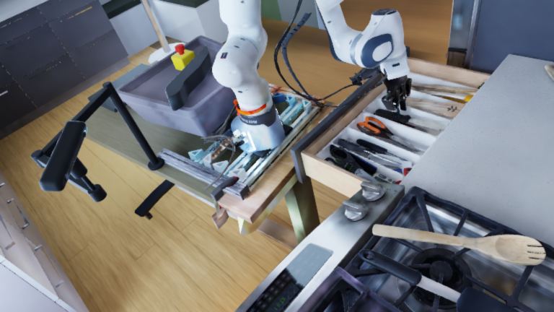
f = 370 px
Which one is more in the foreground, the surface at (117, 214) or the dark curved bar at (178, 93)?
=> Pretty sure it's the dark curved bar at (178, 93).
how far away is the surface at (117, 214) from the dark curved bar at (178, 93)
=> roughly 1.464 metres
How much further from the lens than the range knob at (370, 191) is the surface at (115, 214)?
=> That's about 1.499 metres.
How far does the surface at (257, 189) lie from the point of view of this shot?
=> It's 1.201 metres away.
